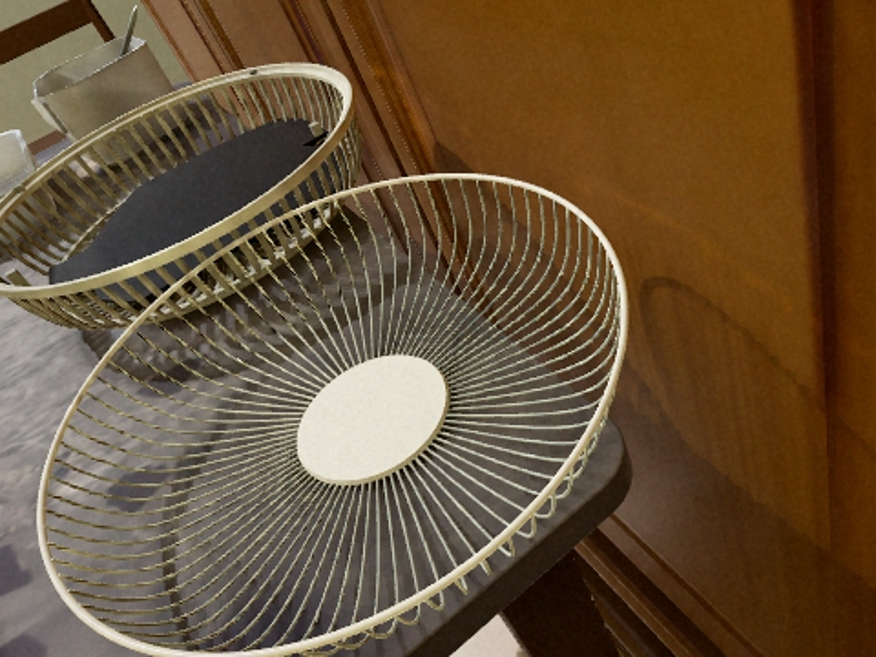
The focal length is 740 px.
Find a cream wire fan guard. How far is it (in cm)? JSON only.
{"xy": [344, 442], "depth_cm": 31.9}
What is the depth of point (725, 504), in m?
0.47
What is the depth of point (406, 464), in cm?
30.3
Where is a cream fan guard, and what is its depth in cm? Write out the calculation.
Position in the image: (72, 309)
Edges: (3, 296), (348, 81)
Span in pixels = √((348 − 3)² + (296 − 81)²) = 407 px
True span ≈ 22.9 cm
Distance from the camera = focal length × true span ÷ span in pixels = 740 × 22.9 ÷ 407 = 41.6 cm
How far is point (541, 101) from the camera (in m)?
0.36
